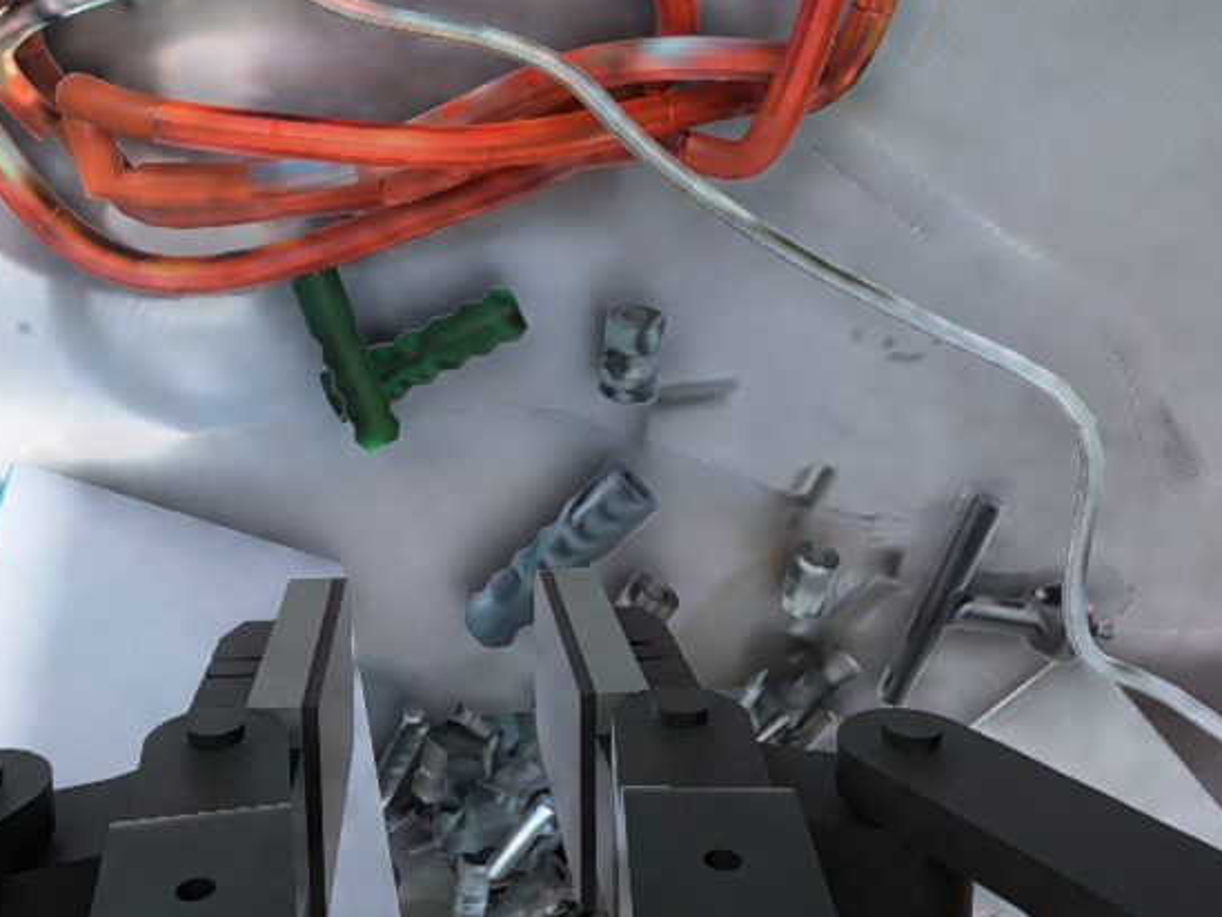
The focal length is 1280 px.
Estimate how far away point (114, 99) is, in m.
0.174
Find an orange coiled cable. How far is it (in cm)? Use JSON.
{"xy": [334, 174], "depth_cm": 19.0}
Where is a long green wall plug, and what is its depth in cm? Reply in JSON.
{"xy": [493, 319], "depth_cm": 20.9}
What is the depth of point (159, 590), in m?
0.205
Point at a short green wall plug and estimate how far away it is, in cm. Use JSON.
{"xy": [375, 412], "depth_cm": 20.3}
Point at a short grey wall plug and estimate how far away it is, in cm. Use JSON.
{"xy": [619, 381], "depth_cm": 21.9}
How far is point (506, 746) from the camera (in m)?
0.255
